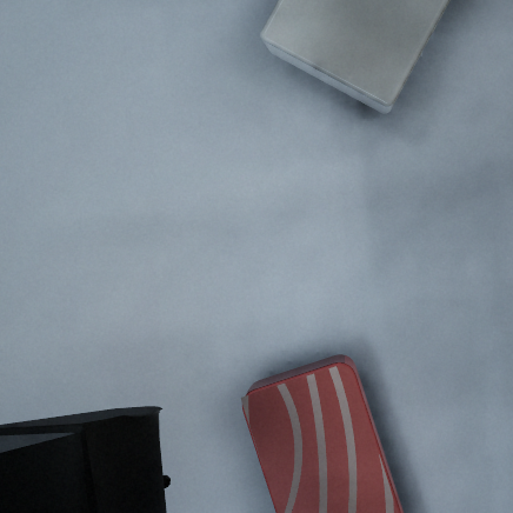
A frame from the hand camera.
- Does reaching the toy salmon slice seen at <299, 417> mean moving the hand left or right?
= left
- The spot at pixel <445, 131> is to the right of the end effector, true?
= Yes
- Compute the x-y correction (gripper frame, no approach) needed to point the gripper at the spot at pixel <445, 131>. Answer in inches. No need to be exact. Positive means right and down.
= 1, -2
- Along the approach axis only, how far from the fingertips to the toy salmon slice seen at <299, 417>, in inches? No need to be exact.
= 3
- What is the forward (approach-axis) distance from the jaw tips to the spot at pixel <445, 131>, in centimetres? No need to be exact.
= 9
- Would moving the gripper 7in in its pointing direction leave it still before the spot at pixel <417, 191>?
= No
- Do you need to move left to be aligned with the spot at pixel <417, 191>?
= No
